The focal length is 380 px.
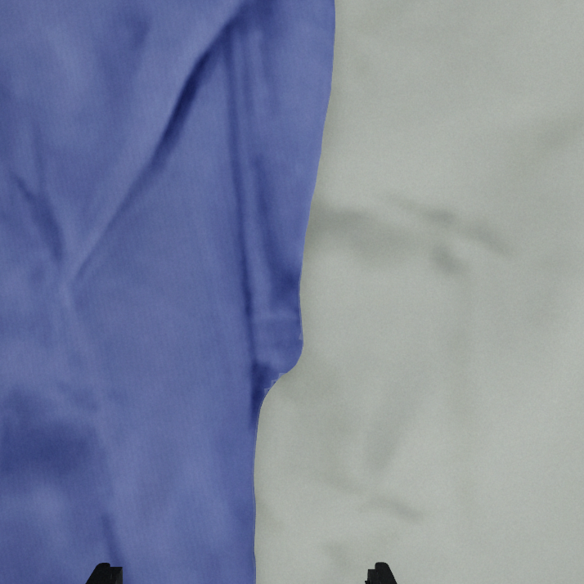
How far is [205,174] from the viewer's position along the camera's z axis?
0.372ft

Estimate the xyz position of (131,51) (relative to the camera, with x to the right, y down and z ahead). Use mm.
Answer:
(-49, -73, 109)

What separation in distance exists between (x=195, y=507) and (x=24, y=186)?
11.9 centimetres

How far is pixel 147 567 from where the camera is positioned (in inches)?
5.04

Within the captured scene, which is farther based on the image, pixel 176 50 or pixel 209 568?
pixel 209 568

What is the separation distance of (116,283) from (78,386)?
1.41 inches

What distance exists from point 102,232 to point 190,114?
46mm

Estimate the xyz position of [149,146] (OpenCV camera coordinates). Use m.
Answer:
(-0.044, -0.045, 0.112)

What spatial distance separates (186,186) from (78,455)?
95 mm

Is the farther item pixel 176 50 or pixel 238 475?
pixel 238 475

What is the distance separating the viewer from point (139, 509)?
12.5 centimetres

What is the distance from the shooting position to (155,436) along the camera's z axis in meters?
0.122

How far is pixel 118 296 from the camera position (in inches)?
4.67

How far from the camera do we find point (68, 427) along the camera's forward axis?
4.79 inches

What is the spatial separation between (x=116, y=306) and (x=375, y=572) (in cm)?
10.7

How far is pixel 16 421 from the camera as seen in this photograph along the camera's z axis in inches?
4.81

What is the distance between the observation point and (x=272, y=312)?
0.121 metres

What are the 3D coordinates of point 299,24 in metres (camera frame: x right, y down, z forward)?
(0.002, -0.083, 0.113)

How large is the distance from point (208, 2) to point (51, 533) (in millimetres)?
177

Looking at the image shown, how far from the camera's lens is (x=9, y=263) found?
0.117 meters
